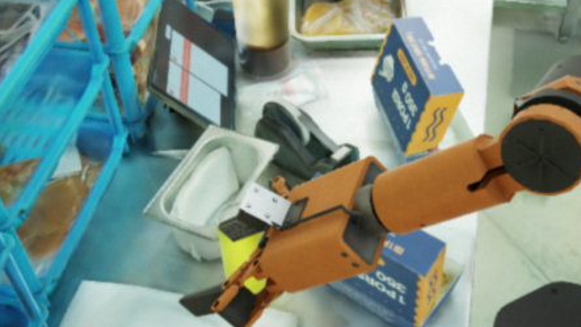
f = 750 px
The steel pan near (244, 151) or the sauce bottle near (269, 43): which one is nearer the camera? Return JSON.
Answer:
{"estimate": "steel pan"}
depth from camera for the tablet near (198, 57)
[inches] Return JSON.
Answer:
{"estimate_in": 46.4}
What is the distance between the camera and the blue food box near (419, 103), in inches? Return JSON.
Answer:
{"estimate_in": 39.5}
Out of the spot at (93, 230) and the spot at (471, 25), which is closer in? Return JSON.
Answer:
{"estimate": "spot at (93, 230)"}
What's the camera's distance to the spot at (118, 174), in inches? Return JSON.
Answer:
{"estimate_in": 43.5}
